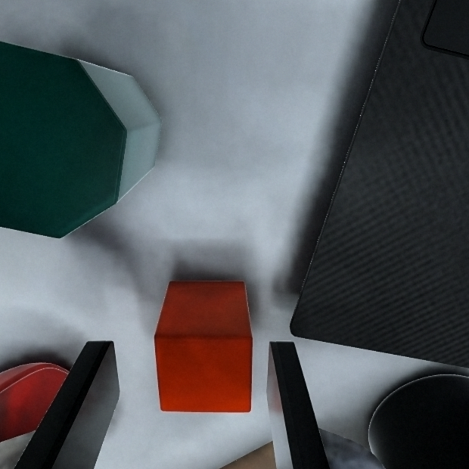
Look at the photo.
**To center the gripper on pixel (51, 305), go left or right?**
Left.

**How far up or down in the gripper frame must the TCP shift to be aligned with pixel (121, 206), in mm?**
41 mm up.

**Looking at the gripper, is pixel (121, 206) off to its left or its right?**
Left.

**How far must the fingertips go to be at pixel (184, 181), in mm?**
57 mm.

**If the end effector travels 40 mm straight along where it's pointed, does it stop short of pixel (51, 305)? Return a boolean.**
False

